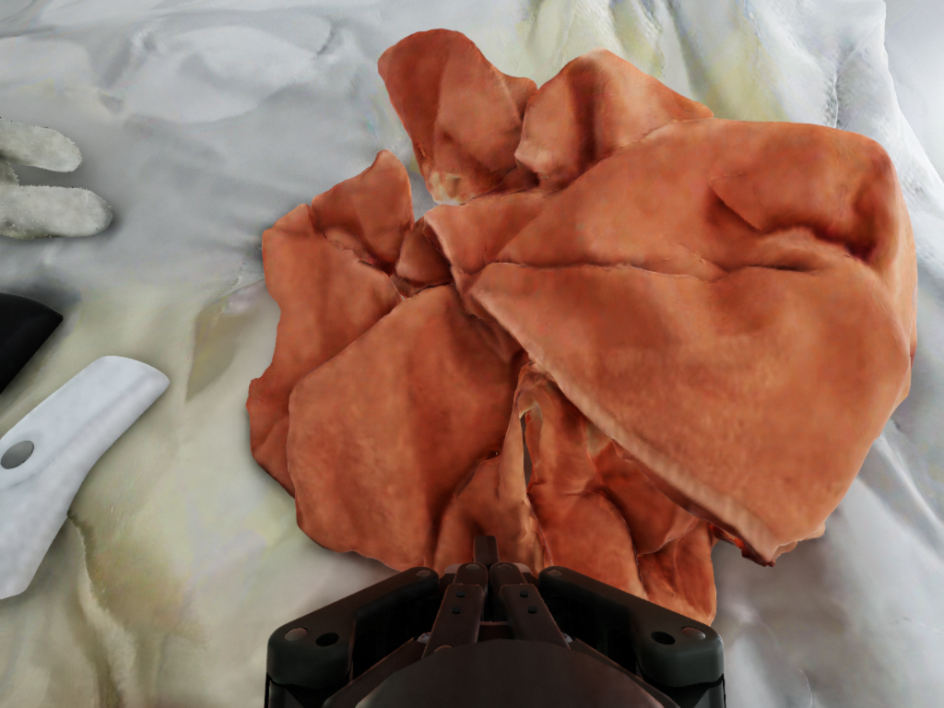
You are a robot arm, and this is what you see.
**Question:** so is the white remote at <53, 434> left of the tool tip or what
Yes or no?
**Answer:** yes

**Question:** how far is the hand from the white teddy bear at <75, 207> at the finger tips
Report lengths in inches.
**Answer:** around 14.9 in

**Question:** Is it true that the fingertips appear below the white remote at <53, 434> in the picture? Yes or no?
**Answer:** yes

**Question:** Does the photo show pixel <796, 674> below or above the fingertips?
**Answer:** below

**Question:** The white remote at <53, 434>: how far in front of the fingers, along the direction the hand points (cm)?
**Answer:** around 1.0 cm

